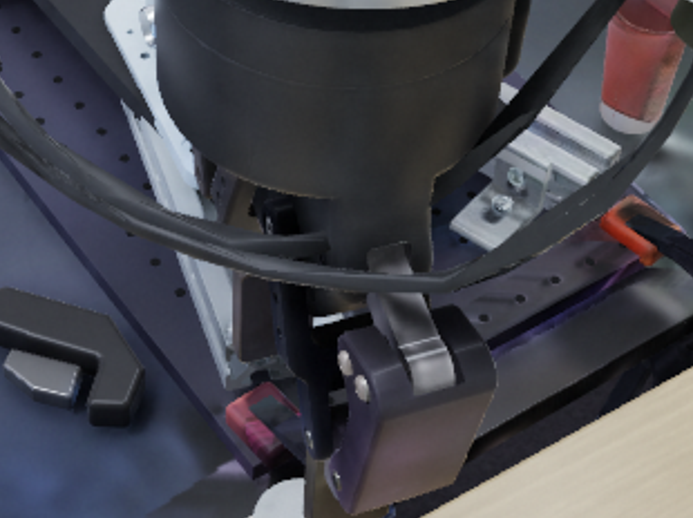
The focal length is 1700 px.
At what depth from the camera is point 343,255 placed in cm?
35.5

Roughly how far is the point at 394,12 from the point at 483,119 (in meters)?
0.044

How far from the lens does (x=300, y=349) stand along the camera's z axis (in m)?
0.388

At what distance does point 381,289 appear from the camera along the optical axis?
34.9cm

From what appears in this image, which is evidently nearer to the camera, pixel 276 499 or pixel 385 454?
pixel 385 454

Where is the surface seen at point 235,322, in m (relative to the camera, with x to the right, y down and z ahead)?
(-0.030, 0.017, 0.468)

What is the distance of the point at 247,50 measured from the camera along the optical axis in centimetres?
32.1

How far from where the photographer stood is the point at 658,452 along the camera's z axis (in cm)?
75.2

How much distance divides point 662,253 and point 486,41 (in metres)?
0.632

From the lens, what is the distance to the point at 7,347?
0.894 meters

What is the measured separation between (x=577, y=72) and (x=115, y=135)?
0.967ft

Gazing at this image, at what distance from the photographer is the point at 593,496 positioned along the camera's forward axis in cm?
73.5

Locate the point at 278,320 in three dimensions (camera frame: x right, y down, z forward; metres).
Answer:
(-0.015, 0.014, 0.389)

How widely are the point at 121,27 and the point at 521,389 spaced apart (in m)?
0.306

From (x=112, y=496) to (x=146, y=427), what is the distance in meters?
0.044

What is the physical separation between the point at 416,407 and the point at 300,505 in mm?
158

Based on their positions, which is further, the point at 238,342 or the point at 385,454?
the point at 238,342

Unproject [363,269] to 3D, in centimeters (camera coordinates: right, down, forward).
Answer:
(0.4, 0.2, 35.6)

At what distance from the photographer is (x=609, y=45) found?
99.8 centimetres

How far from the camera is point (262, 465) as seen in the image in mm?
848
